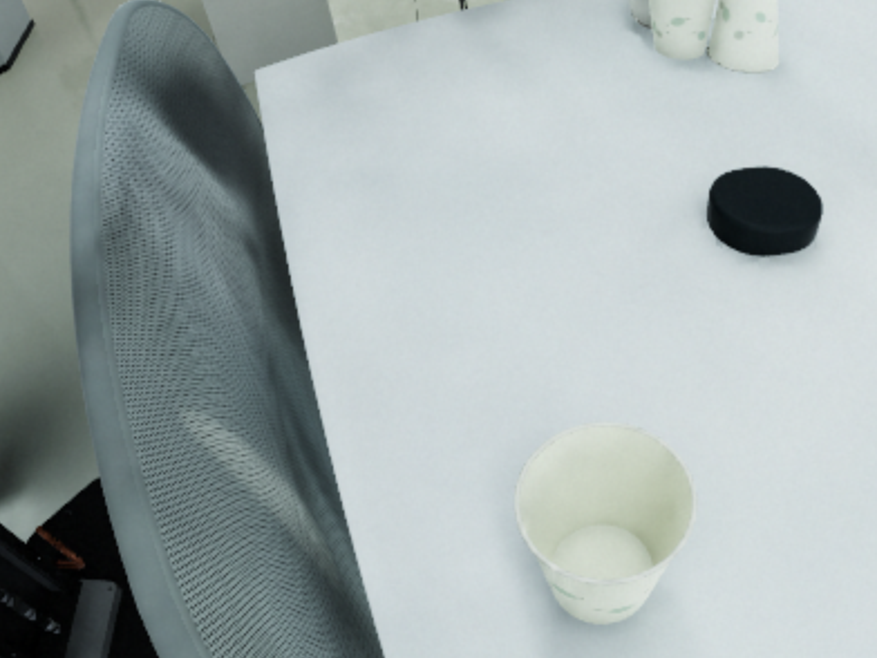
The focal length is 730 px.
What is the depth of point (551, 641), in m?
0.340
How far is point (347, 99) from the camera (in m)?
0.646
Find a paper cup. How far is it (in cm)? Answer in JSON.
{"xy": [614, 475], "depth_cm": 33.4}
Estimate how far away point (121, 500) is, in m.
0.244
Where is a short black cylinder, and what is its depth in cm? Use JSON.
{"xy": [743, 224], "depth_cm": 45.3}
